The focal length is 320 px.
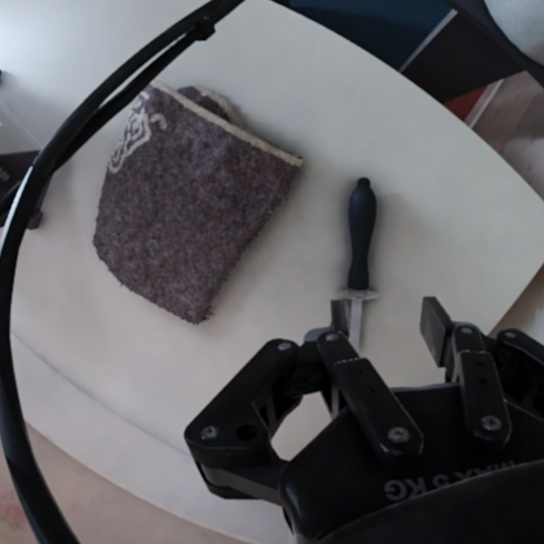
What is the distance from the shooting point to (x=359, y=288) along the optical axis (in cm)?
27.8

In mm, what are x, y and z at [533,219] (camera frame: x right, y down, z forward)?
(263, -56, 245)

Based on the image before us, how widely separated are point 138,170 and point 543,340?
45.0 centimetres

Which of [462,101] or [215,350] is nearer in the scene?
[215,350]

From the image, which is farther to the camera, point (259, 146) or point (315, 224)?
point (315, 224)

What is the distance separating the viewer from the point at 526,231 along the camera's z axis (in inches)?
9.88

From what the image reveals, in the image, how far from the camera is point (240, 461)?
0.240ft

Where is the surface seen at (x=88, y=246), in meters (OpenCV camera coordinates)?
(-0.216, -0.030, 0.335)

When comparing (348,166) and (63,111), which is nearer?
(348,166)

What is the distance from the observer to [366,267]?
275 millimetres

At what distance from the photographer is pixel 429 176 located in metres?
0.26

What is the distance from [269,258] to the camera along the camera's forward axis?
0.30 meters

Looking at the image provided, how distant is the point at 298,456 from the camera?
71 millimetres

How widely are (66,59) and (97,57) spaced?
0.05 m

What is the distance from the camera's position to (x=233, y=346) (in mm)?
345

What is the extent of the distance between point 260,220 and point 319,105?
11.4 centimetres

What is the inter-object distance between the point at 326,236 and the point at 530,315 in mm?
279
